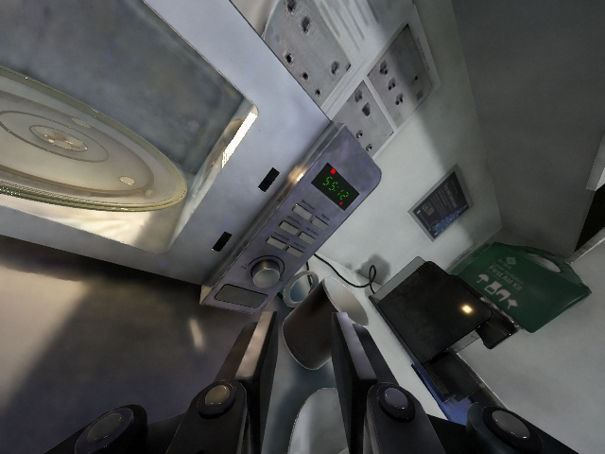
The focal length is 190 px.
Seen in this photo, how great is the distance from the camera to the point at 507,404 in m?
0.836

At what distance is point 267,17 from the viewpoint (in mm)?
336

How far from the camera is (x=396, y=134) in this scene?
1.788 ft

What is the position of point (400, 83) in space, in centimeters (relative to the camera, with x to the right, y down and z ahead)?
(23.9, -35.0, 47.0)

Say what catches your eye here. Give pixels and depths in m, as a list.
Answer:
- coffee machine [437, 297]: 0.552 m
- mug [306, 336]: 0.259 m
- glass microwave turntable [93, 164]: 0.222 m

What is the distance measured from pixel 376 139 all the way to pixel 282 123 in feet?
1.478

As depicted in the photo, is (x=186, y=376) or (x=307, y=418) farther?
(x=307, y=418)

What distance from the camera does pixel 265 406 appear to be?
0.186 ft

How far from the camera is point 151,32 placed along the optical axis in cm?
29.7

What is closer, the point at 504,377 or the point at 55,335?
the point at 55,335

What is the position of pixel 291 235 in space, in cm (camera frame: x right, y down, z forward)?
(-1.2, 0.9, 20.7)

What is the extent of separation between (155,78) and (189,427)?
46.6 centimetres

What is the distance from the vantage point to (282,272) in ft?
0.768

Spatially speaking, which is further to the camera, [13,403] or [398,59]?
[398,59]

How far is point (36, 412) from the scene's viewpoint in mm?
113

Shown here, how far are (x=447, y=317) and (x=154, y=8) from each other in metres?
0.730

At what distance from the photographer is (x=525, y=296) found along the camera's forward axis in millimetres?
838

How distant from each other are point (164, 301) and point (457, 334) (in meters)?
0.645
